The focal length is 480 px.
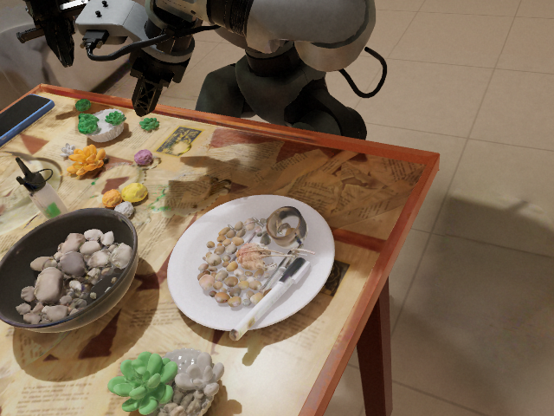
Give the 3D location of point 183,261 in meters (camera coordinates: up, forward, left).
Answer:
(-0.058, 0.524, 0.101)

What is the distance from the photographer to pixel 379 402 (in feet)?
3.146

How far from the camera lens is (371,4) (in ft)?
1.323

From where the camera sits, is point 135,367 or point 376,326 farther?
point 376,326

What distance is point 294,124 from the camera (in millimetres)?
751

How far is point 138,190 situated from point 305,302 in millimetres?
290

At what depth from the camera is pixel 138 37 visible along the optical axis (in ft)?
1.679

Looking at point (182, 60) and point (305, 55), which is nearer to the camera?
point (305, 55)

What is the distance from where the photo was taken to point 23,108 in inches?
33.10

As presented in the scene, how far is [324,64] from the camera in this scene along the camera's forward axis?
43.1 centimetres

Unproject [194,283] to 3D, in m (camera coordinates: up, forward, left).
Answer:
(-0.080, 0.509, 0.087)

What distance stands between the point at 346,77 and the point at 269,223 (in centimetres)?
17.3

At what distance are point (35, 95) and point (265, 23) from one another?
631mm

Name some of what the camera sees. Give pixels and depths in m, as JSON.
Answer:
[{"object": "white squeeze bottle", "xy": [48, 203], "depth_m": 0.607}, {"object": "dark grey bowl", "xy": [9, 292], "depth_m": 0.511}, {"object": "large orange succulent", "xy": [92, 162], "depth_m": 0.700}, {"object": "blue cased phone", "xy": [32, 104], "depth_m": 0.846}]

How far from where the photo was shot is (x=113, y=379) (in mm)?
417

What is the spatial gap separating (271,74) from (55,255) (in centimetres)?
40.9

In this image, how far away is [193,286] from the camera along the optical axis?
50.5cm

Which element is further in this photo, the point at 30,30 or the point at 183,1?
the point at 30,30
